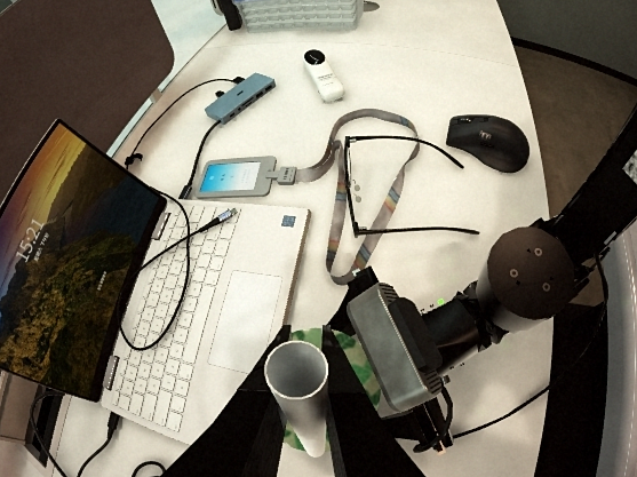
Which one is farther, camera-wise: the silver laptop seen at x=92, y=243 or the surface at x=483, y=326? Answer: silver laptop seen at x=92, y=243
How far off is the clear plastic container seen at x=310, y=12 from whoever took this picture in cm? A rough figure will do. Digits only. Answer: 62
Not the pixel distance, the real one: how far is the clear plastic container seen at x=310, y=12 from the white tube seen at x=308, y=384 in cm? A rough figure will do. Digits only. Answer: 76
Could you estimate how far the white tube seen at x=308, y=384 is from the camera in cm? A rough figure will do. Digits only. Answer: 8
